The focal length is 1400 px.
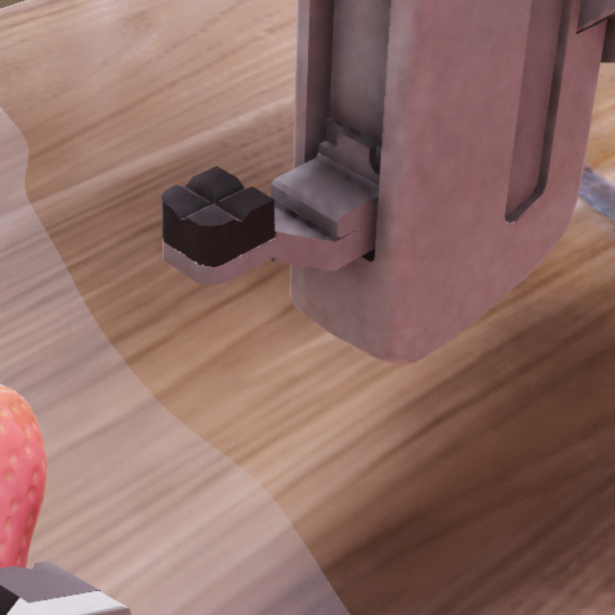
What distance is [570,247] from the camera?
54.0 cm

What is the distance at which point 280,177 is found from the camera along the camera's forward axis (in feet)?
1.018

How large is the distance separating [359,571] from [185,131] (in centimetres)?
20.4

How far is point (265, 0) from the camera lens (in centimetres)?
62.1

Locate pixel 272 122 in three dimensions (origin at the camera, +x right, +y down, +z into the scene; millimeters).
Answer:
(-14, -75, 561)

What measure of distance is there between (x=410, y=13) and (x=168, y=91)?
0.300 metres

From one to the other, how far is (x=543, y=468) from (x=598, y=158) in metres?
0.173

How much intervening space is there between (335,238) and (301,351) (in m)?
0.177

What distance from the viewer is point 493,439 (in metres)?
0.465

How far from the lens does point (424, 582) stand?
1.383 feet

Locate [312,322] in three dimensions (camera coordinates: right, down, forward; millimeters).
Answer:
(2, 5, 487)

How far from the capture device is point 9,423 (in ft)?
0.654

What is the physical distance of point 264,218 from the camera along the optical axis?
0.926 ft

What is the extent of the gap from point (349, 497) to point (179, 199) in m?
0.181

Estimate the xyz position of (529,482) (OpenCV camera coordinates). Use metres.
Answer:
(0.071, 0.056, 0.455)

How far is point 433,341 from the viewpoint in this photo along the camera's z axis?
1.104 feet

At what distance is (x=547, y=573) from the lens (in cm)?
43.2
